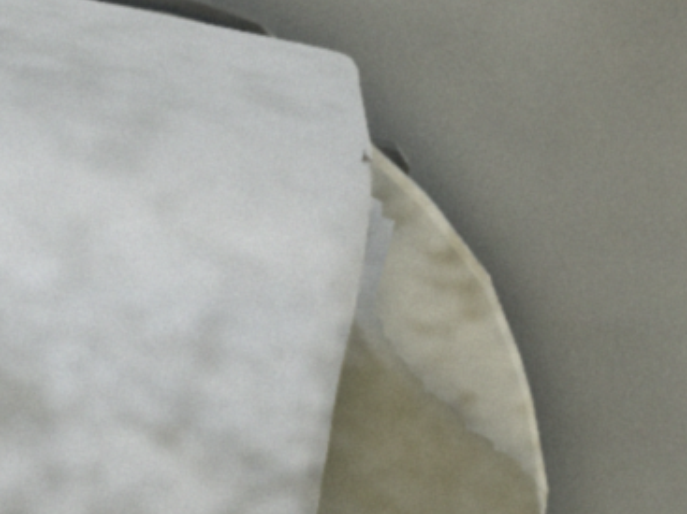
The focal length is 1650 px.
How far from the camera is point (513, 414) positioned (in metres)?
0.105

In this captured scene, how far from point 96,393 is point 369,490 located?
2.7cm

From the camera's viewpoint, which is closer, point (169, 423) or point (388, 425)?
point (169, 423)

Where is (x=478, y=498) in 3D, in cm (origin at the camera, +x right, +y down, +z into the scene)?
(0.8, 1.5, 10.3)

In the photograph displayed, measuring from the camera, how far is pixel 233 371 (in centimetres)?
7.8

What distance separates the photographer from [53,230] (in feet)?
0.248

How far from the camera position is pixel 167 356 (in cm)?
7.7

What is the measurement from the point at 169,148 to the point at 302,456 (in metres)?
0.016

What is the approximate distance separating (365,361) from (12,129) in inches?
1.28

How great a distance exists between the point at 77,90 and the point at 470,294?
32mm

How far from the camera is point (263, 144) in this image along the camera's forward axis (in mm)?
79

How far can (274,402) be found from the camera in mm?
78

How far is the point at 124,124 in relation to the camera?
0.256 ft

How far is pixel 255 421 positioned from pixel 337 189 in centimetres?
1.2

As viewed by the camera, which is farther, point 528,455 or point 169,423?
point 528,455

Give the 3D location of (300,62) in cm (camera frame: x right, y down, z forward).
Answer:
(-0.2, -1.1, 9.1)

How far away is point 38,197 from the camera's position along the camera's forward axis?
0.076m

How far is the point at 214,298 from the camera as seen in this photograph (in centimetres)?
7.7

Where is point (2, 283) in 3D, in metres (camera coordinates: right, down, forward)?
(-0.016, 0.001, 0.075)
